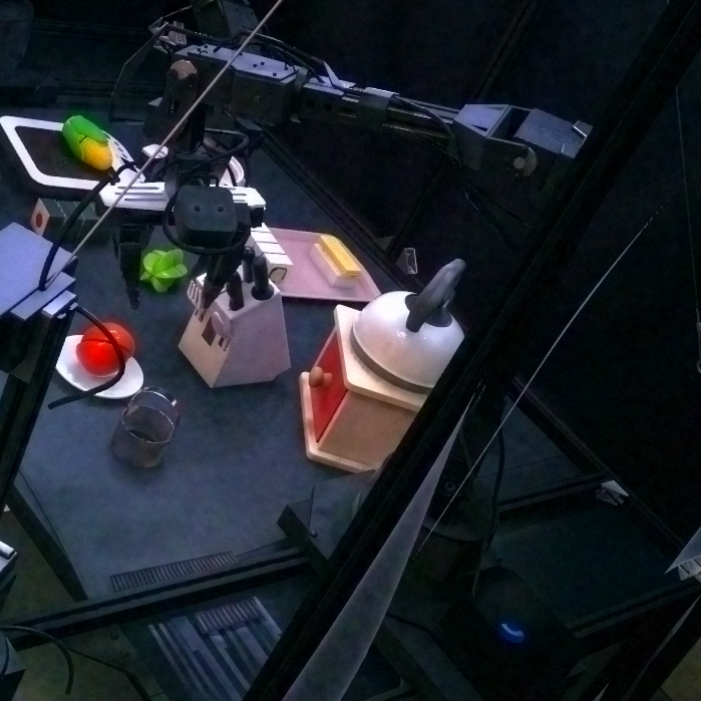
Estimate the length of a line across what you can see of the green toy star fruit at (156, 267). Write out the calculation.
Actual span ≈ 4.8 cm
Opposite edges: (151, 252), (166, 290)
Span in the image = √((166 - 151)² + (290 - 252)²) = 41 px
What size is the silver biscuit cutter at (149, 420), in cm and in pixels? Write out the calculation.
Actual span ≈ 8.1 cm
Opposite edges: (128, 463), (165, 390)
Span in the image = √((165 - 128)² + (463 - 390)²) = 82 px
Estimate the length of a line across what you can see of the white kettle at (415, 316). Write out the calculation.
Actual span ≈ 13.8 cm
Opposite edges: (379, 376), (449, 262)
Span in the image = √((449 - 379)² + (376 - 262)²) = 134 px
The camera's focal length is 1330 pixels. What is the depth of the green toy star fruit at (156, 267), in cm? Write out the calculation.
Depth = focal length × actual span / span in the image = 1330 × 4.8 / 41 = 155.7 cm
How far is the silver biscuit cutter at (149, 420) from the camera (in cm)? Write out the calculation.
Depth = focal length × actual span / span in the image = 1330 × 8.1 / 82 = 131.4 cm
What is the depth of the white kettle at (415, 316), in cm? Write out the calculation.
Depth = focal length × actual span / span in the image = 1330 × 13.8 / 134 = 137.0 cm
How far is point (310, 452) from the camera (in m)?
1.416
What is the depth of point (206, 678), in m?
1.119
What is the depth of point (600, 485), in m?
1.586
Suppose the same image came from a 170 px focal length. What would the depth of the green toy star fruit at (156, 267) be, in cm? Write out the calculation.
Depth = focal length × actual span / span in the image = 170 × 4.8 / 41 = 19.9 cm
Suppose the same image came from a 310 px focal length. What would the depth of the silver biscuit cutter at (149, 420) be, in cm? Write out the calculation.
Depth = focal length × actual span / span in the image = 310 × 8.1 / 82 = 30.6 cm
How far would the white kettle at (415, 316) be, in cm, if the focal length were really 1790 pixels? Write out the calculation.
Depth = focal length × actual span / span in the image = 1790 × 13.8 / 134 = 184.3 cm
